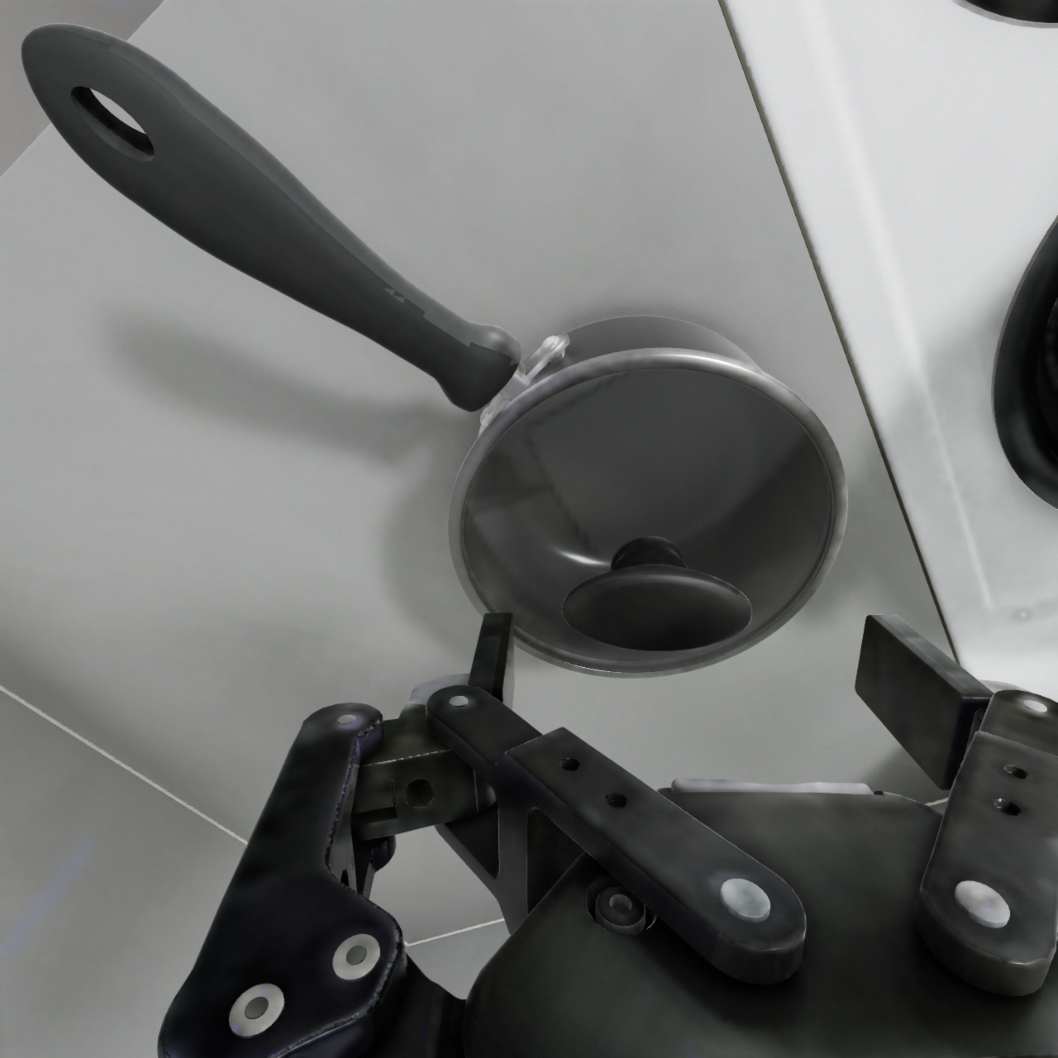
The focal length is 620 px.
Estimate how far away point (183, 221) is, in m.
0.156
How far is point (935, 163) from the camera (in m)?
0.241
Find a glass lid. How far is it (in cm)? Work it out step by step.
Pixel: (686, 490)
Edges: (449, 513), (847, 513)
Apparent size = 847 − 449 = 398 px
Physical size ≈ 15.1 cm
Distance from the camera = focal length × physical size ÷ apparent size = 620 × 15.1 ÷ 398 = 23.5 cm
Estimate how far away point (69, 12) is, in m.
0.941
